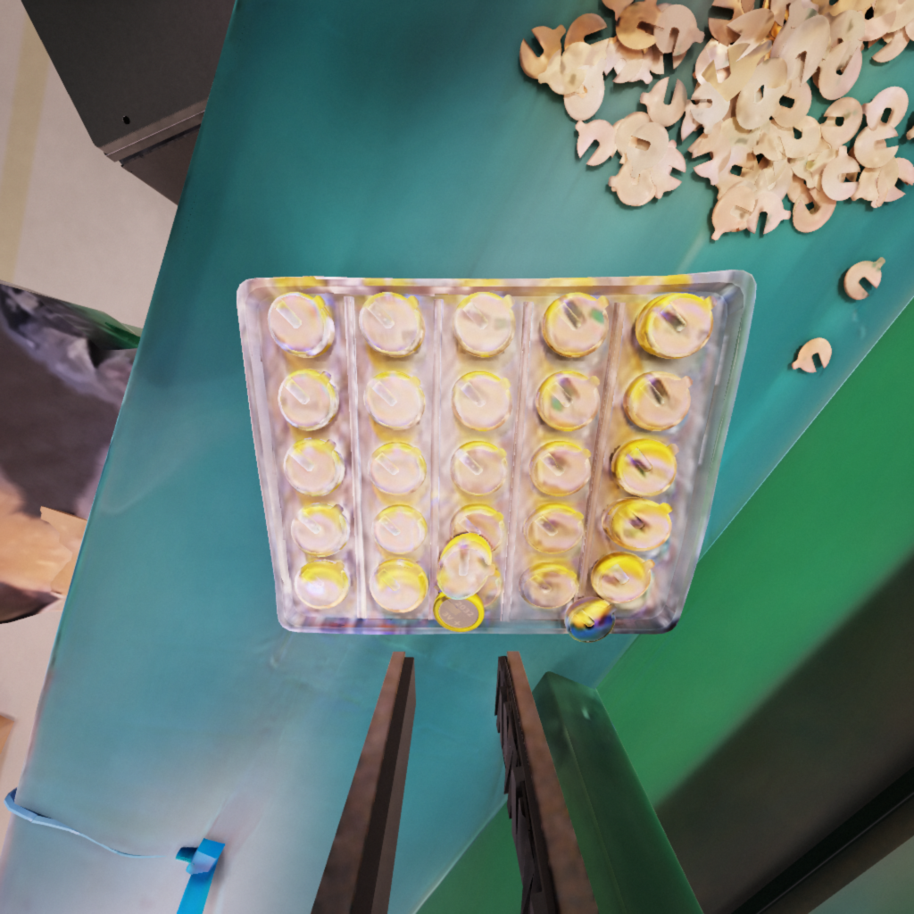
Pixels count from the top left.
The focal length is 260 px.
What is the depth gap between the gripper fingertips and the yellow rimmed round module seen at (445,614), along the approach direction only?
0.024 m.

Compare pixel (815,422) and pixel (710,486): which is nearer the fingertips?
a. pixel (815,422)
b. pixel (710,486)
b

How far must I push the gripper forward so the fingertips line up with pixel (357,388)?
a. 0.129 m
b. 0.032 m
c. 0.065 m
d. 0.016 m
b

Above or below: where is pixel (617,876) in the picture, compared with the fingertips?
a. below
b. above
a

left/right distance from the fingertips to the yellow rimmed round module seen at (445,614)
Left by 0.004 m.

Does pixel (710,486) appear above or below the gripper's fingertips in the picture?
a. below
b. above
b

